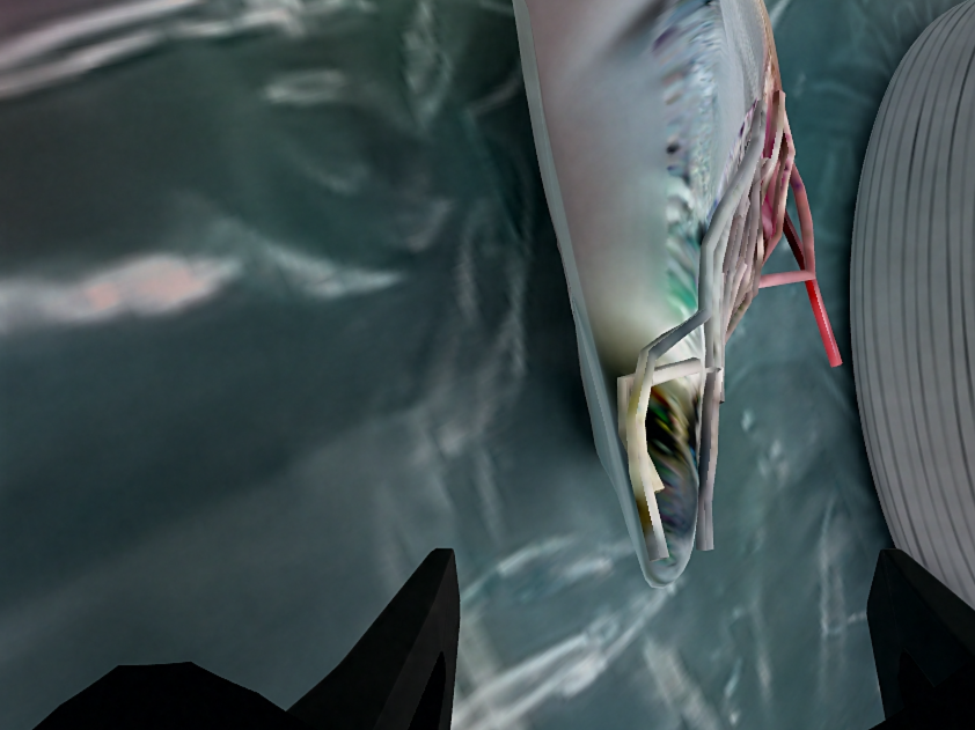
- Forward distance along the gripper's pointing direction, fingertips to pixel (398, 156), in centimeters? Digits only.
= 10.9
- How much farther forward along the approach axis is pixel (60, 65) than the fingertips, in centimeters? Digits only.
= 7.7
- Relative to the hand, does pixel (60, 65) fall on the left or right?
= left
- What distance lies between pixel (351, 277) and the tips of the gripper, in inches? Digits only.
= 4.2
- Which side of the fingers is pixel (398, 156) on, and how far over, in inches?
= left: 2.3
